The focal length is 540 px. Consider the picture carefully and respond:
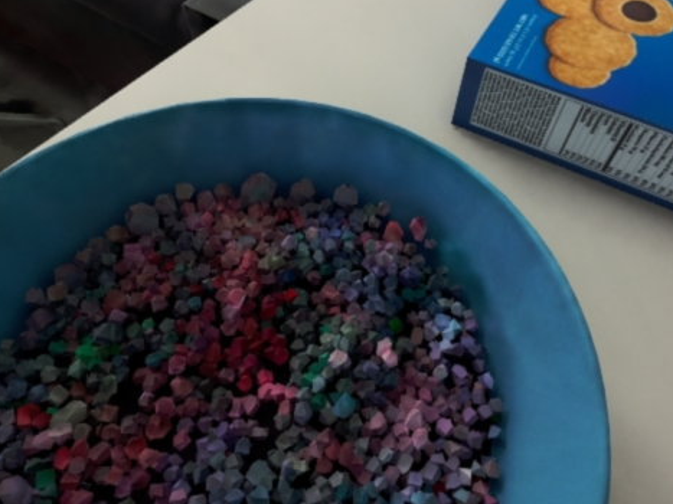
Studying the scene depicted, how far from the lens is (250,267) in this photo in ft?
0.576

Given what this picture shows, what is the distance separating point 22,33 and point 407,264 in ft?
4.618

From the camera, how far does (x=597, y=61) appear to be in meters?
0.225

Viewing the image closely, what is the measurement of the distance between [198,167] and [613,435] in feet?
0.552

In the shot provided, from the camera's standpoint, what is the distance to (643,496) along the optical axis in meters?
0.173

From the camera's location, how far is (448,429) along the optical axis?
5.76 inches

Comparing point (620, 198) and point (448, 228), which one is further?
point (620, 198)

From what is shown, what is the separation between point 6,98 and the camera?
134.2 centimetres

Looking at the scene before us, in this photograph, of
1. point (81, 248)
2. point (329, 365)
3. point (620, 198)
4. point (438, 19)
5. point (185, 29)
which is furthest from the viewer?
point (185, 29)

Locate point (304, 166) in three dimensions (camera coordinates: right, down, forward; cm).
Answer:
(-1.0, -3.0, 18.5)

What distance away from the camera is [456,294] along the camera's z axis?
0.168 metres

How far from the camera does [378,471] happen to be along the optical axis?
0.472 ft

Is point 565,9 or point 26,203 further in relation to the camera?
point 565,9

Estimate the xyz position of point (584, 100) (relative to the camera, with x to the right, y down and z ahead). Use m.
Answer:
(0.104, -0.063, 0.214)

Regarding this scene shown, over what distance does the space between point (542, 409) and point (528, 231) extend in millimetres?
47

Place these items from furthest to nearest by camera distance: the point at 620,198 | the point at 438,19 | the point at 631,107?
the point at 438,19 → the point at 620,198 → the point at 631,107

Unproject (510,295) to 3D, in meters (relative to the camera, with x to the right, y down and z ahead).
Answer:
(0.051, 0.013, 0.154)

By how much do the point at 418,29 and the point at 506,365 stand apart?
0.725ft

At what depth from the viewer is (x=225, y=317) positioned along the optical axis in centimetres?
16.9

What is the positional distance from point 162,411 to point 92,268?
0.186ft

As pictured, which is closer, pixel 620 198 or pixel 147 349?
pixel 147 349

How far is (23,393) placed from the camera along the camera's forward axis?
0.158 m

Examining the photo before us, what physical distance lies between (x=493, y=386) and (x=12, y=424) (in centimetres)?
13.1
